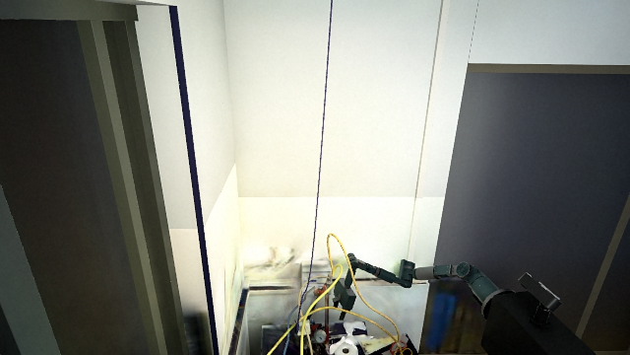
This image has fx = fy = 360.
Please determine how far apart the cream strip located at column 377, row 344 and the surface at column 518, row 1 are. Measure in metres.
1.80 meters
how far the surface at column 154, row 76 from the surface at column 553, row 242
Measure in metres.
2.42 meters
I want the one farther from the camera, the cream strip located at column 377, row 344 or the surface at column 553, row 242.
the surface at column 553, row 242
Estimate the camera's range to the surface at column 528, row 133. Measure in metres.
1.99 meters
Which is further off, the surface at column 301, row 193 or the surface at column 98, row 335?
the surface at column 301, row 193
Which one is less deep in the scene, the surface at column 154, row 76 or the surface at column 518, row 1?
the surface at column 154, row 76
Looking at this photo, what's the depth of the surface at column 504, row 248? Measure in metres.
2.28 meters
